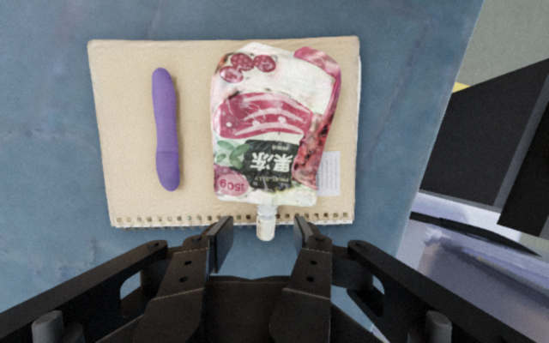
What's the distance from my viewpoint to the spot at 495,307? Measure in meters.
0.22 m
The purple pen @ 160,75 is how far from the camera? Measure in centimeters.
13 cm
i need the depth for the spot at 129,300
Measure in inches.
3 in
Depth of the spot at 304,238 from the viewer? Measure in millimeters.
99 mm
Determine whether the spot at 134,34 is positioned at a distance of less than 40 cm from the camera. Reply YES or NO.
YES
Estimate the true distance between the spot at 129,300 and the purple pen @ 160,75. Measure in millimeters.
138 mm
